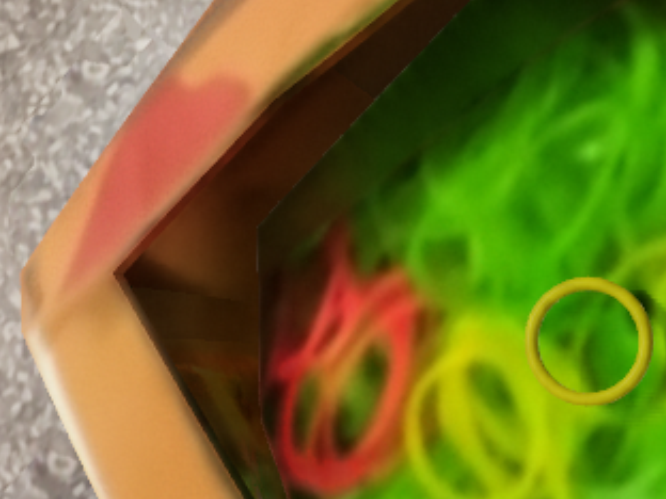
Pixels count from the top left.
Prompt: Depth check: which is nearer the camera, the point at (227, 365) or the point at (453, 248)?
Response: the point at (453, 248)

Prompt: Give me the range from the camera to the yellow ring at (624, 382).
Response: 143 millimeters

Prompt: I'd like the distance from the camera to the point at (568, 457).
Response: 153 millimeters

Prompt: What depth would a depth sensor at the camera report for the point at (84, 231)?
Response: 170 millimeters

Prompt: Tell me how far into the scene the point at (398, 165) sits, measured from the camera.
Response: 168 millimeters

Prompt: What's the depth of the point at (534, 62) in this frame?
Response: 157 millimeters

